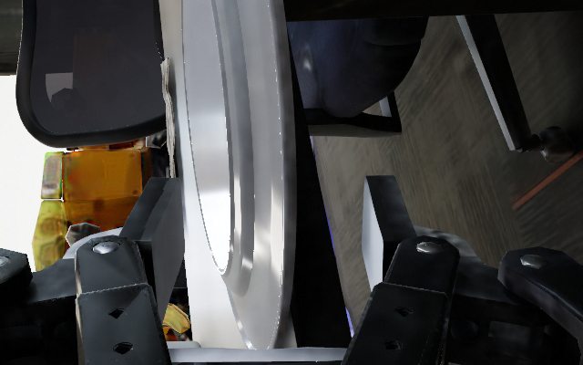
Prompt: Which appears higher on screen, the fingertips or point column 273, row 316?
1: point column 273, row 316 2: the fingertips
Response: 2

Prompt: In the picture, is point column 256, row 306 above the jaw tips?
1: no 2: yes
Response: 1

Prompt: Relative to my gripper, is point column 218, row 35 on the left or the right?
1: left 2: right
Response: 1

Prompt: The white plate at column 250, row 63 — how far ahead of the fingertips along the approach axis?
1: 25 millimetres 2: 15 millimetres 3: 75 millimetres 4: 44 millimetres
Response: 1

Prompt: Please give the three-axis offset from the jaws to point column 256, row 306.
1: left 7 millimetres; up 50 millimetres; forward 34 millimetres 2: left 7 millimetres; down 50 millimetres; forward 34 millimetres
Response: 2

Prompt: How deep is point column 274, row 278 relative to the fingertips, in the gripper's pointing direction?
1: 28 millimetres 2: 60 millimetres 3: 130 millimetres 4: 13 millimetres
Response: 4

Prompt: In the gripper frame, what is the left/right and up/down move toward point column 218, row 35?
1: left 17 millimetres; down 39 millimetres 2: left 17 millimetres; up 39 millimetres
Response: 2

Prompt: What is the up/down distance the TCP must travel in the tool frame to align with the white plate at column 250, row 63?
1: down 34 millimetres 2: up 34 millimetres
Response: 2

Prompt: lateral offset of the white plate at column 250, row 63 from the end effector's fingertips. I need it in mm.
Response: left 7 millimetres

